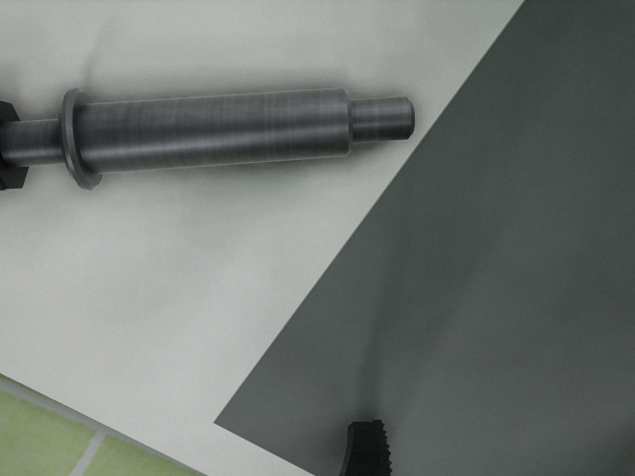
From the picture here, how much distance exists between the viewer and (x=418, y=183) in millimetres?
103

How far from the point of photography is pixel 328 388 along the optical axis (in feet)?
0.39

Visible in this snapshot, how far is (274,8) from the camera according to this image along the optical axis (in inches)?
3.61

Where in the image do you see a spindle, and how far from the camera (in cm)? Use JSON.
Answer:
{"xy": [257, 131], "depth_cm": 8.7}

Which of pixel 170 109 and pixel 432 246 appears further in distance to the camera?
pixel 432 246

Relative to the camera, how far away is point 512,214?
0.10 meters

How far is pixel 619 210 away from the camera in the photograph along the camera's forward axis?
0.346ft

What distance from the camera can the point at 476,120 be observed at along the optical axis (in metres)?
0.10

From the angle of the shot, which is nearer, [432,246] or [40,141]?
[40,141]

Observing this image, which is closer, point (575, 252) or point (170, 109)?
point (170, 109)

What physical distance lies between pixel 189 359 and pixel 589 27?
0.310ft

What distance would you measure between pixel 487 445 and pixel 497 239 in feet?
0.16

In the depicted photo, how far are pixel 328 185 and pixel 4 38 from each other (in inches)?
2.29

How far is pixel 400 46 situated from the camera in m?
0.09

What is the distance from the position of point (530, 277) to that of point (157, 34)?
0.264 feet

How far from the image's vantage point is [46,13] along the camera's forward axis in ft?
0.30

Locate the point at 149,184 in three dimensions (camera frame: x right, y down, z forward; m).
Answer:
(-0.030, -0.010, 0.102)

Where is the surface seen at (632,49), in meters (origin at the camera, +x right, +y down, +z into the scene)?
(0.053, -0.032, 0.095)
